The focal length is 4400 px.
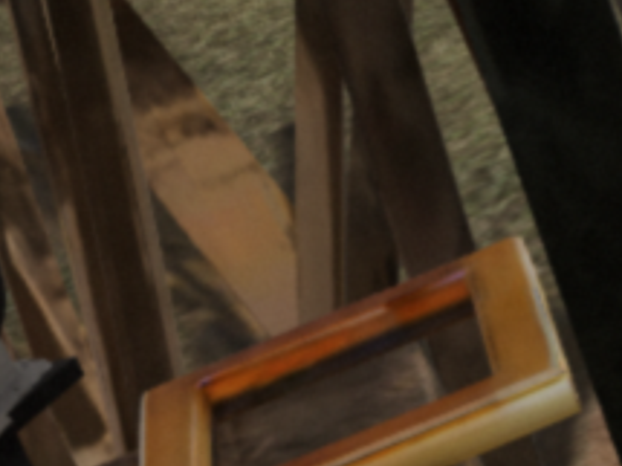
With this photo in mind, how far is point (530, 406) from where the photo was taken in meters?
2.54

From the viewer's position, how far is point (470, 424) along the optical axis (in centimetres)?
253.8

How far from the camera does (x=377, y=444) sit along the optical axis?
254.4 cm

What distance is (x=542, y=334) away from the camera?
2.61 metres

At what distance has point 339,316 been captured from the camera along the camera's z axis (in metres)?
2.83

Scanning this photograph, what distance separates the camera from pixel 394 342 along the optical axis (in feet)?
9.23

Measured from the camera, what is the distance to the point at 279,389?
2819 millimetres

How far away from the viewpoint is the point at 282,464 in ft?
8.46

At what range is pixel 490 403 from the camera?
2.54 meters
